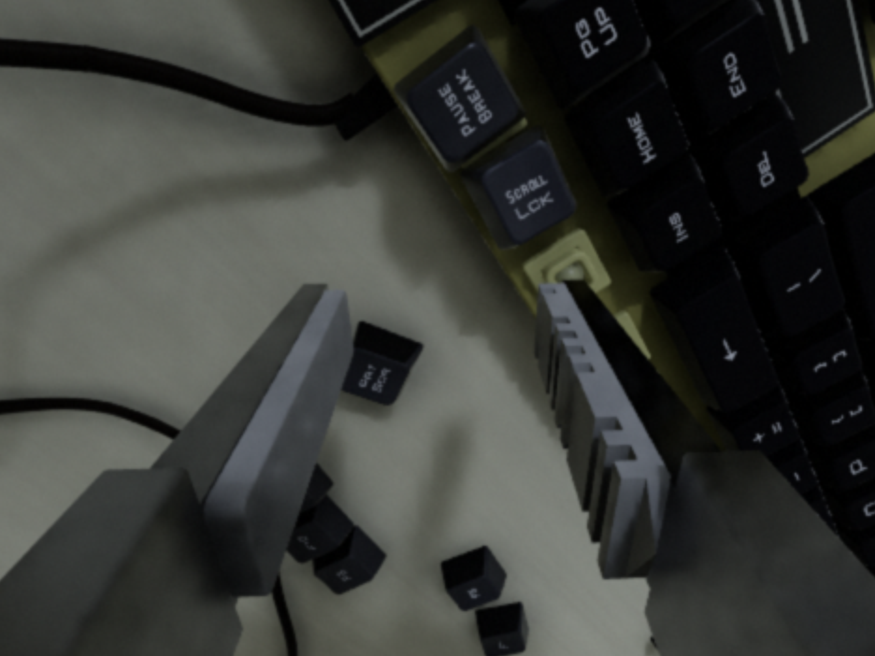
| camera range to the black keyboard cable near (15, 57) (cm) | 7.7 |
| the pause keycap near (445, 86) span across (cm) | 1.7 |
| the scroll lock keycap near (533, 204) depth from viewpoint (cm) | 9.4 |
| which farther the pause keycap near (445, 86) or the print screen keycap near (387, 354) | print screen keycap |
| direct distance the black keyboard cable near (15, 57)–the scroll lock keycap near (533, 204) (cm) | 8.4 |
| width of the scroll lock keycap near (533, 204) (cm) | 1.8 |
